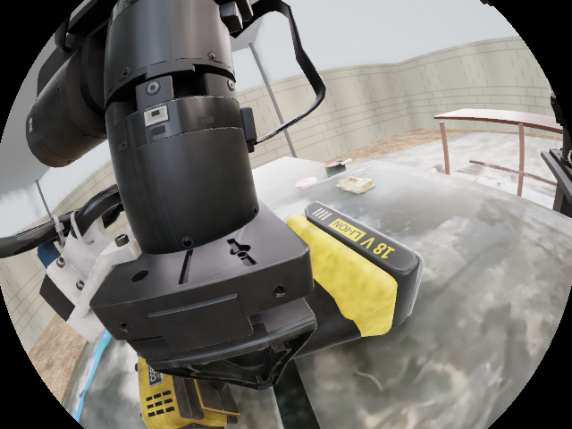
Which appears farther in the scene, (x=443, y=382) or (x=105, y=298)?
(x=443, y=382)

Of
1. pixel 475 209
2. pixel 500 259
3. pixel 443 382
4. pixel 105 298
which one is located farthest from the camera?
pixel 475 209

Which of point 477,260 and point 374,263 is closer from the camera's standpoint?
point 374,263

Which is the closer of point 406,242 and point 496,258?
point 496,258

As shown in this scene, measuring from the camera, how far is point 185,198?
54mm

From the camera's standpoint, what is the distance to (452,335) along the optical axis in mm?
83

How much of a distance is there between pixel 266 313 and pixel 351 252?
5.9cm

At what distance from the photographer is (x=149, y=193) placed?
0.165 ft

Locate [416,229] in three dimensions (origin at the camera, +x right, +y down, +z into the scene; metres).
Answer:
(0.144, 0.016, 0.192)

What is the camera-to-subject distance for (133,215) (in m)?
0.054

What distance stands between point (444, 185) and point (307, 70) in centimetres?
28.7

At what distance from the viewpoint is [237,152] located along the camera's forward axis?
65mm

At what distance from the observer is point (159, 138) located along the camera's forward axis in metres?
0.047

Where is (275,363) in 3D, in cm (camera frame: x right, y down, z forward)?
(-0.5, 6.7, 7.4)

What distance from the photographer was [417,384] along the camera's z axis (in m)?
0.069

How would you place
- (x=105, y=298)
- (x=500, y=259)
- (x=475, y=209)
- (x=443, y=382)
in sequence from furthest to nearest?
1. (x=475, y=209)
2. (x=500, y=259)
3. (x=443, y=382)
4. (x=105, y=298)

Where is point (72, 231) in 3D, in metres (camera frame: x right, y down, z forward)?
(-0.098, 0.008, 0.056)

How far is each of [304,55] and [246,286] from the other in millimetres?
90

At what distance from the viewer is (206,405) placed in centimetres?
6.4

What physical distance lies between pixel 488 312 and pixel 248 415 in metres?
0.177

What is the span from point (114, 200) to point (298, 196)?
1.205 feet

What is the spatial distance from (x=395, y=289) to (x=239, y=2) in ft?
0.464

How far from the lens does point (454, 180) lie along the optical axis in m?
0.239
